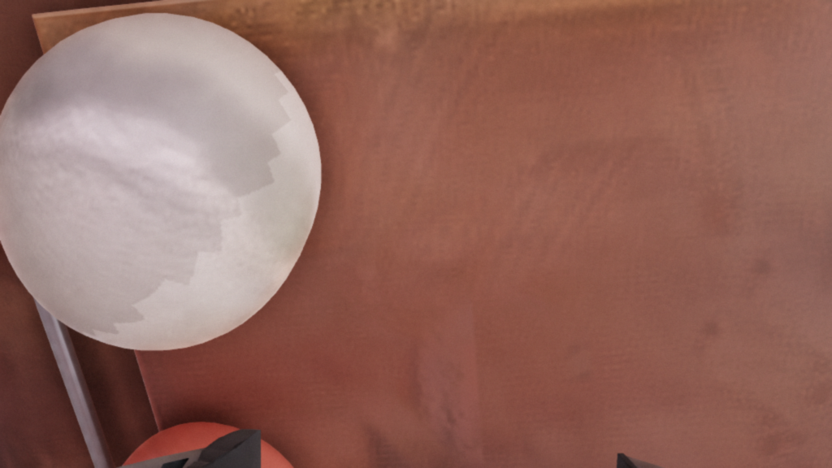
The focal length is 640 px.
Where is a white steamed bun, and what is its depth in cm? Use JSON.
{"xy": [184, 175], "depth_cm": 13.1}
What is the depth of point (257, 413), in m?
0.222
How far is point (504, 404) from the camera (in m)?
0.215
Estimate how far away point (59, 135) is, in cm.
12.8
